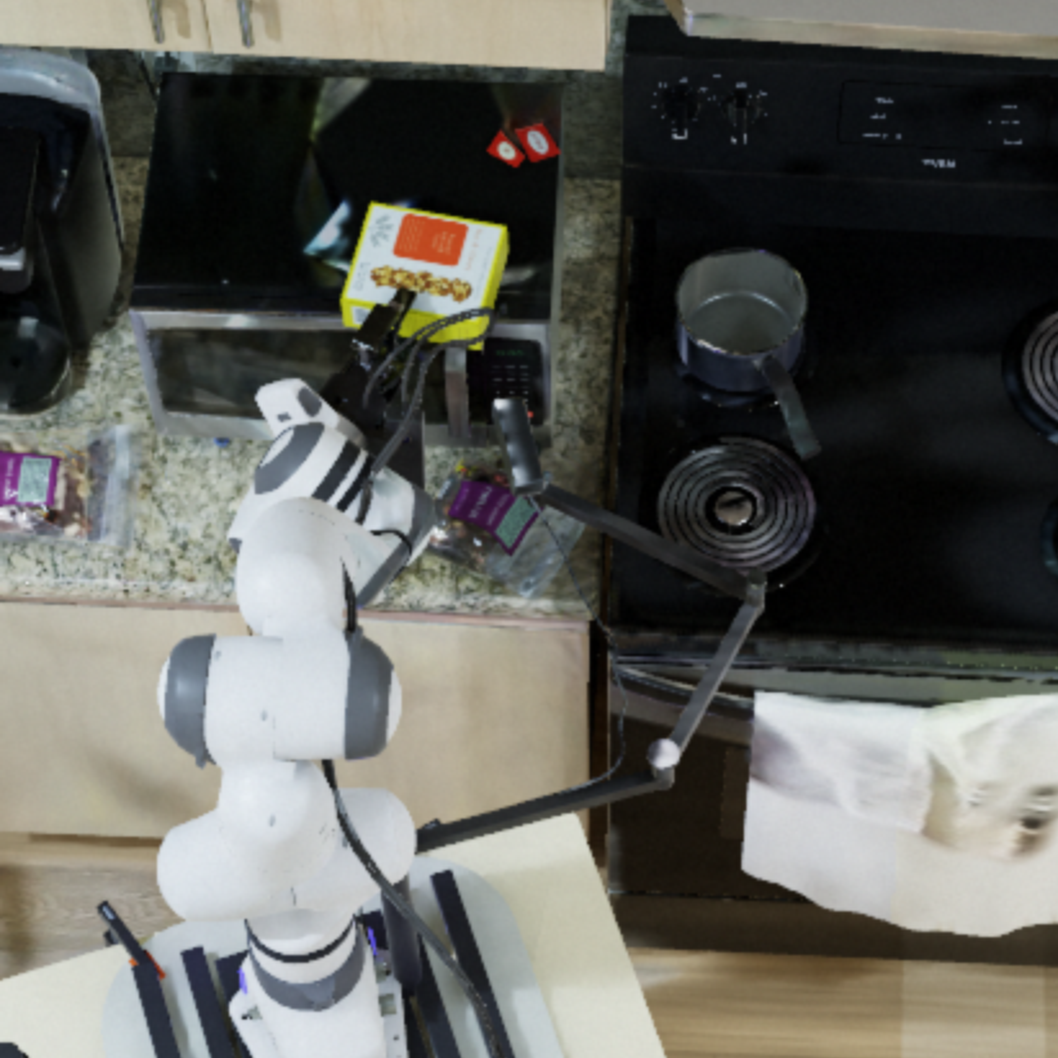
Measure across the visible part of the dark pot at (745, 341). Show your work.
True span ~ 13.7 cm
Edge pixels: (682, 359), (800, 349)
Apparent span = sqrt((800 - 682)**2 + (359 - 349)**2) = 118 px
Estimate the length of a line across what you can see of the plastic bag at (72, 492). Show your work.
True span ~ 13.7 cm
Edge pixels: (72, 427), (72, 539)
Apparent span = 539 - 427 = 112 px
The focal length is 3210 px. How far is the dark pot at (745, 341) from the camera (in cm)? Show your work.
Depth = focal length * true span / apparent span = 3210 * 13.7 / 118 = 372.7 cm
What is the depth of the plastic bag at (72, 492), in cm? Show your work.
Depth = focal length * true span / apparent span = 3210 * 13.7 / 112 = 392.7 cm
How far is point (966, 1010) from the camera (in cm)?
433.0
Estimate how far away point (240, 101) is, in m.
3.65
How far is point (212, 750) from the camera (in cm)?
290.1
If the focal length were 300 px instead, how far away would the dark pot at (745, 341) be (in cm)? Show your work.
Depth = focal length * true span / apparent span = 300 * 13.7 / 118 = 34.8 cm
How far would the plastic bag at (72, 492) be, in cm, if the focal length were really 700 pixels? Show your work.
Depth = focal length * true span / apparent span = 700 * 13.7 / 112 = 85.6 cm
